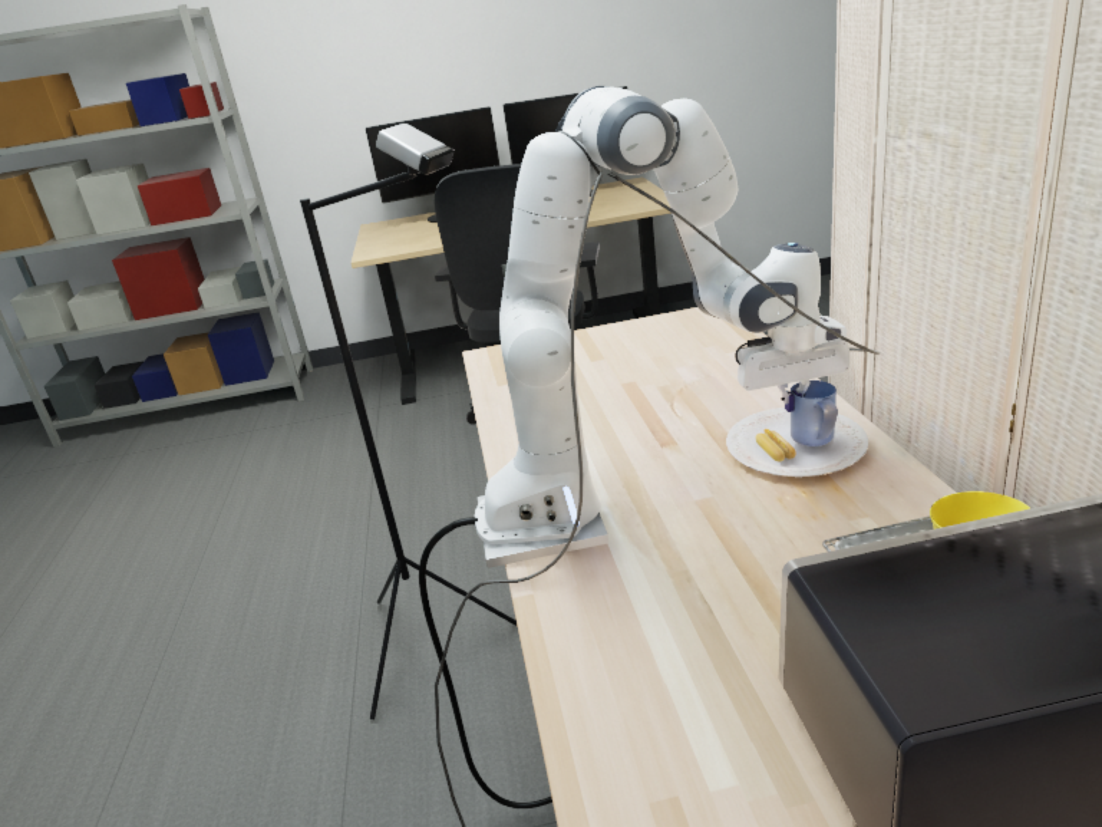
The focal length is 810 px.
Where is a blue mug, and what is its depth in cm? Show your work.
Pixel: (811, 411)
Endpoints: (814, 380), (814, 446)
Size in pixels = 446 - 380 = 66 px
Physical size ~ 12.7 cm
Depth = focal length * physical size / size in pixels = 810 * 12.7 / 66 = 155.9 cm
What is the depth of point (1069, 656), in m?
0.734
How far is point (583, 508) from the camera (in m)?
1.368
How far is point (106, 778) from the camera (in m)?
2.062
